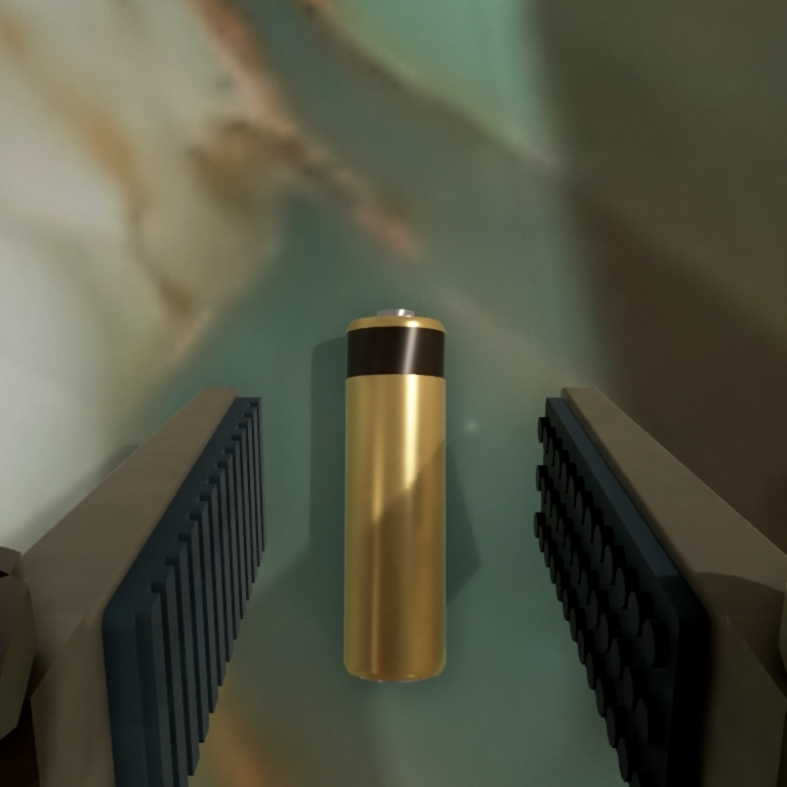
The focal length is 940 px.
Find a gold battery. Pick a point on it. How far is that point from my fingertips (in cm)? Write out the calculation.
Where the fingertips would meet: pixel (399, 472), depth ~ 11.4 cm
Gold battery: pixel (390, 564), depth ~ 12.3 cm
Forward = object depth - fingertip depth = 12.3 - 11.4 = 0.9 cm
Right of the fingertips ~ -0.1 cm
Down from the fingertips ~ 1.3 cm
Straight-line distance = sqrt(forward**2 + right**2 + down**2) = sqrt(0.9**2 + (-0.1)**2 + 1.3**2) = 1.6 cm
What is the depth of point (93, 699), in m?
0.058
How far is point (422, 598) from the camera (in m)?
0.123
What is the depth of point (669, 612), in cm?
6.2
